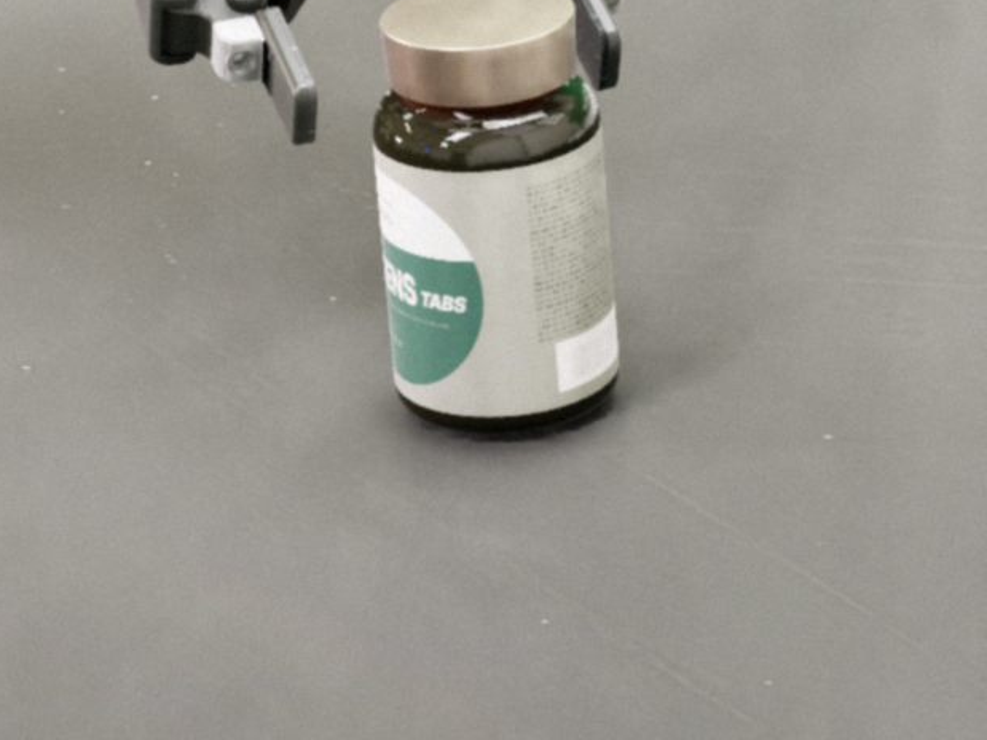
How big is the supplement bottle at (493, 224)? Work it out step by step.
True size ≈ 9.4 cm
Endpoints: (485, 107), (510, 433)
Size in the image = √((510 - 485)² + (433 - 107)²) = 327 px
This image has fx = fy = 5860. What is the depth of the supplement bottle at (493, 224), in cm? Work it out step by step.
Distance = focal length × true size / size in the image = 5860 × 9.4 / 327 = 168.5 cm
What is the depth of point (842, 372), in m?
1.653
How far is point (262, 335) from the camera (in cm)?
171.6
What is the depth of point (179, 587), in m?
1.566
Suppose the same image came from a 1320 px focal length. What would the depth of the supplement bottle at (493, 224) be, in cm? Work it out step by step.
Distance = focal length × true size / size in the image = 1320 × 9.4 / 327 = 37.9 cm
